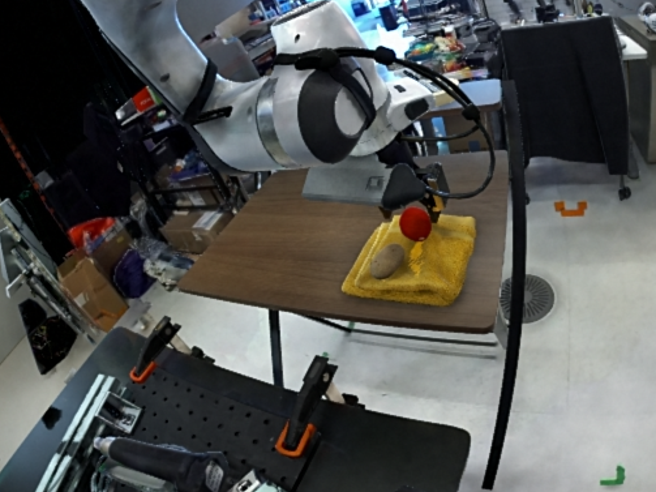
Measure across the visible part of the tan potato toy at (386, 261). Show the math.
True span ≈ 6.1 cm
Edge pixels: (372, 276), (402, 246)
Span in the image = √((402 - 372)² + (276 - 246)²) = 42 px
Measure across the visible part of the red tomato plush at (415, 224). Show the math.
True span ≈ 5.1 cm
Edge pixels: (415, 207), (415, 241)
Span in the image = 241 - 207 = 34 px
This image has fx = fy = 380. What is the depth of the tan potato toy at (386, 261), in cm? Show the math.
Distance from the camera = focal length · true span / span in the image = 380 · 6.1 / 42 = 55.2 cm
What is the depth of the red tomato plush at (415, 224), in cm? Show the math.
Distance from the camera = focal length · true span / span in the image = 380 · 5.1 / 34 = 57.0 cm
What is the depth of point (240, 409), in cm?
37.9
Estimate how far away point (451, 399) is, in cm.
98.9
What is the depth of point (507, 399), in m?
0.689
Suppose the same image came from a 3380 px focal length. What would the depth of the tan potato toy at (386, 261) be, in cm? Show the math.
Distance from the camera = focal length · true span / span in the image = 3380 · 6.1 / 42 = 490.9 cm
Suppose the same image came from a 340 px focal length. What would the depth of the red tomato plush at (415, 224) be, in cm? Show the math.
Distance from the camera = focal length · true span / span in the image = 340 · 5.1 / 34 = 51.0 cm
